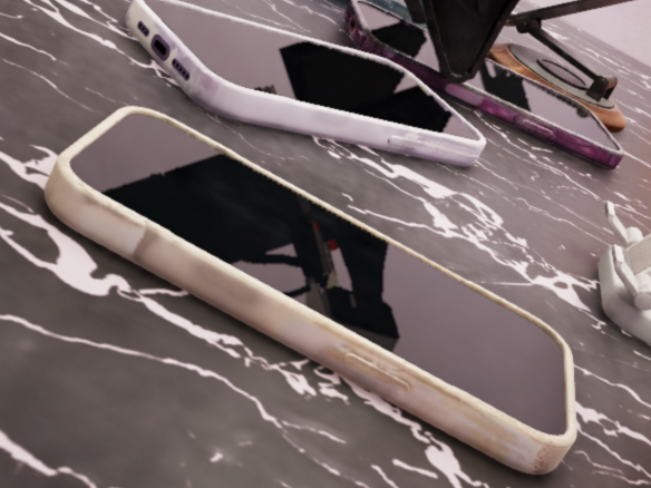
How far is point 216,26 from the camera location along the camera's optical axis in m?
0.49

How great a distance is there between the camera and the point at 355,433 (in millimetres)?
298

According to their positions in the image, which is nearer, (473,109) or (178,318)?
(178,318)

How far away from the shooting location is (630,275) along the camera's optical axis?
0.45m

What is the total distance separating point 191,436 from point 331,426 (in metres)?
0.04

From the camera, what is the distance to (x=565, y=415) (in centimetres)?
33.5

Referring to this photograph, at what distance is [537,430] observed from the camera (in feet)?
1.05

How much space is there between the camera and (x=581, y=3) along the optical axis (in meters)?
0.72

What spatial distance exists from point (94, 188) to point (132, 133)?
46 mm

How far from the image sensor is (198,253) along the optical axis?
31.2 centimetres

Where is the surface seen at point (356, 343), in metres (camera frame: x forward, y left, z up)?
(0.313, -0.008, -0.025)

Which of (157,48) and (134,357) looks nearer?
(134,357)

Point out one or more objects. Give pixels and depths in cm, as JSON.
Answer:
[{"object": "phone", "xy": [264, 283], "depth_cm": 31.7}]

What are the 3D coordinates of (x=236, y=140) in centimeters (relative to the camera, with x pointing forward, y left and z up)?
(42.7, 3.0, 3.5)

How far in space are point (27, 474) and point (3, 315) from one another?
5.0 centimetres

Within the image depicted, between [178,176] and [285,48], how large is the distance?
0.17m

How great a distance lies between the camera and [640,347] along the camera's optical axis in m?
0.44

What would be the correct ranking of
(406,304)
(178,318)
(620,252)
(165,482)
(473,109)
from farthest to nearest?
(473,109) → (620,252) → (406,304) → (178,318) → (165,482)
